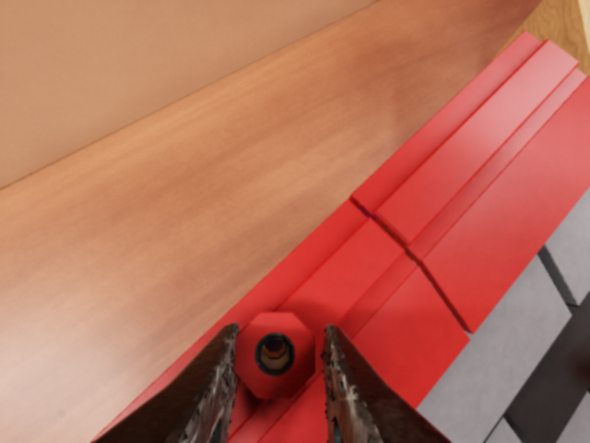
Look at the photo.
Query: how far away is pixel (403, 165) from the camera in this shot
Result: 126 millimeters, roughly.
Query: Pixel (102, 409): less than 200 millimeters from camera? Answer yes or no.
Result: No
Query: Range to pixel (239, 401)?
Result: The depth is 97 millimeters.
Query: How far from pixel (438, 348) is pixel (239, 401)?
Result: approx 73 millimeters
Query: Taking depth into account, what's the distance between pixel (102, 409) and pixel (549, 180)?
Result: Close to 392 millimeters.
